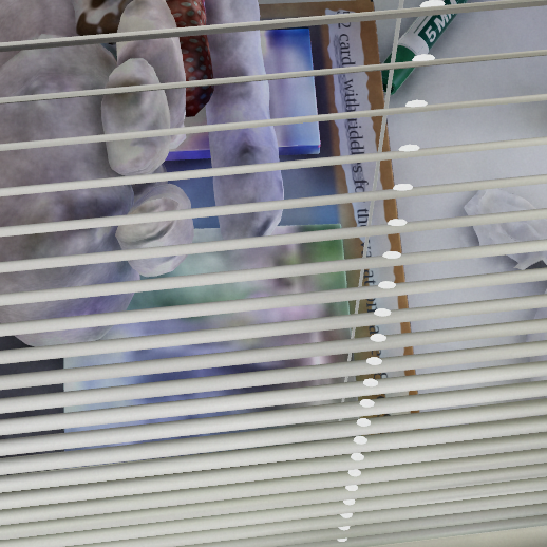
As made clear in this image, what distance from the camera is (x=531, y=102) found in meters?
0.893

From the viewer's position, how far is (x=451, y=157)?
874mm

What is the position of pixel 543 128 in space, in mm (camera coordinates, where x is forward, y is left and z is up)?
(885, -164, 88)

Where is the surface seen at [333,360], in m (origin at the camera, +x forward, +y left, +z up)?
(0.757, -0.031, -0.045)

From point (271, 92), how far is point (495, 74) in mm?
161

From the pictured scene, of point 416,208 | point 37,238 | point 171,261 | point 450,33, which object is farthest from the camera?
point 450,33

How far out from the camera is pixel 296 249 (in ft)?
2.576

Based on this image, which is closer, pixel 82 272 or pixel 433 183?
pixel 82 272

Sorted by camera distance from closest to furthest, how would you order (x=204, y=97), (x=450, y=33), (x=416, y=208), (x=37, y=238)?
1. (x=37, y=238)
2. (x=204, y=97)
3. (x=416, y=208)
4. (x=450, y=33)

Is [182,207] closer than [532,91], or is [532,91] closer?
[182,207]

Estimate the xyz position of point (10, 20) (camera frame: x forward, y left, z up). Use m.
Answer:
(0.776, 0.139, 0.133)

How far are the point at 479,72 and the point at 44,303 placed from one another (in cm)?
34.1

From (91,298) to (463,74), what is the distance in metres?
0.308

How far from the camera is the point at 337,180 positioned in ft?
2.654

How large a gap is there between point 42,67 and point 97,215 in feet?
0.296

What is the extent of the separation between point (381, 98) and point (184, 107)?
13.6 centimetres

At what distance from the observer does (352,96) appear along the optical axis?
833 millimetres

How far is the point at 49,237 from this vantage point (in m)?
0.667

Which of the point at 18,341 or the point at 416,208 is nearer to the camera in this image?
the point at 18,341

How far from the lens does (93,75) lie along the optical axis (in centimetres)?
72.3

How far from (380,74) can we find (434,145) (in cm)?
6.4

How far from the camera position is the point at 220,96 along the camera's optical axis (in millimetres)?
785

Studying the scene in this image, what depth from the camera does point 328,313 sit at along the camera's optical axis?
0.769 m
